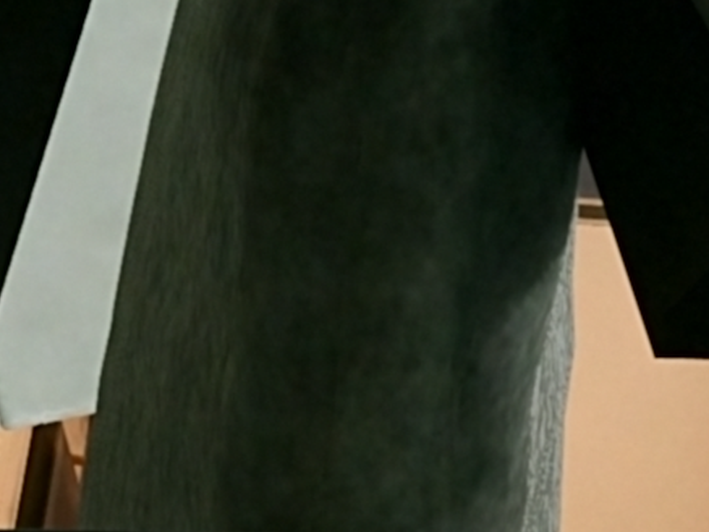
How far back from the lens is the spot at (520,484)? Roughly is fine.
0.09 m
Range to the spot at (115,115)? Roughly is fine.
0.92 m
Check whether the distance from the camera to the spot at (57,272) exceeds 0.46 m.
Yes
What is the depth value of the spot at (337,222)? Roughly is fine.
0.07 m
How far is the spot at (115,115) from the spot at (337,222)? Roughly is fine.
0.87 m
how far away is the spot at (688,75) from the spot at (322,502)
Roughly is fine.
0.03 m
